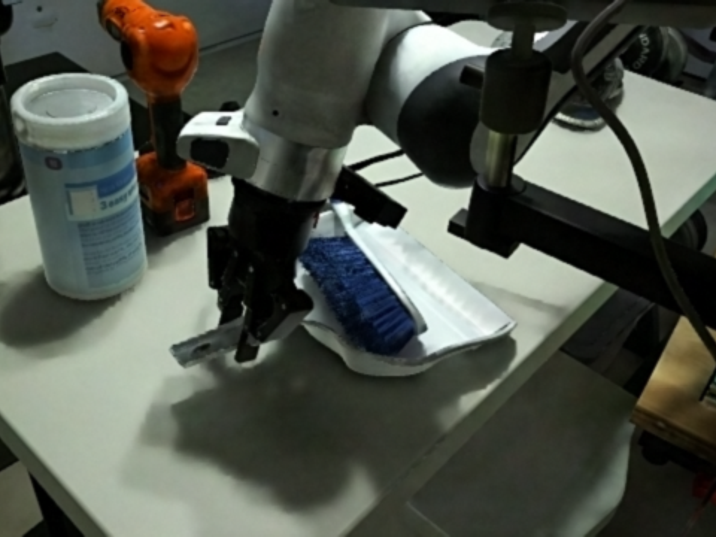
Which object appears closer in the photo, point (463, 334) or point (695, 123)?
point (463, 334)

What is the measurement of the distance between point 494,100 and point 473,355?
0.467 metres

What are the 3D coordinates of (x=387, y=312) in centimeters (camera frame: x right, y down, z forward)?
(2.9, 4.4, 71.6)

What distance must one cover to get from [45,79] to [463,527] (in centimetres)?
68.0

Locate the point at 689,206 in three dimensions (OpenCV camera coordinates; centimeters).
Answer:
(47.2, -8.8, 105.1)

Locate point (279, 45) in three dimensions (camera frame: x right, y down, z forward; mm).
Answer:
(-56, -159, 510)

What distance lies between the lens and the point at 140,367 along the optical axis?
690 millimetres

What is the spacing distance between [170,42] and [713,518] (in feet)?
5.141

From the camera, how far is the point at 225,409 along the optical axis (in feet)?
2.168

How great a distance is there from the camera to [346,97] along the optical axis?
0.529 m

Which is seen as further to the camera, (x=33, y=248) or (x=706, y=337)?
(x=33, y=248)

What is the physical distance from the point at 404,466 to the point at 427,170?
265 mm

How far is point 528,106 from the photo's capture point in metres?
0.308

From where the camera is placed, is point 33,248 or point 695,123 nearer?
point 33,248

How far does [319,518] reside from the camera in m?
0.584

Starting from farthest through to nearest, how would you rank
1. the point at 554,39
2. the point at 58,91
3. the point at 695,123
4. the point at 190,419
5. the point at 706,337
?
the point at 695,123
the point at 58,91
the point at 190,419
the point at 554,39
the point at 706,337

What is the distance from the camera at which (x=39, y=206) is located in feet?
2.264

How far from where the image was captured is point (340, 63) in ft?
1.671

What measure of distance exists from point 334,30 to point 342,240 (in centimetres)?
32.3

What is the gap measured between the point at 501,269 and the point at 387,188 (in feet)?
0.679

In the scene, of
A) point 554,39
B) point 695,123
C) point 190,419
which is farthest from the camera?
point 695,123

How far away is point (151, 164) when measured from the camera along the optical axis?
84.5 centimetres

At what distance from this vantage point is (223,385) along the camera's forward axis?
68.3 cm
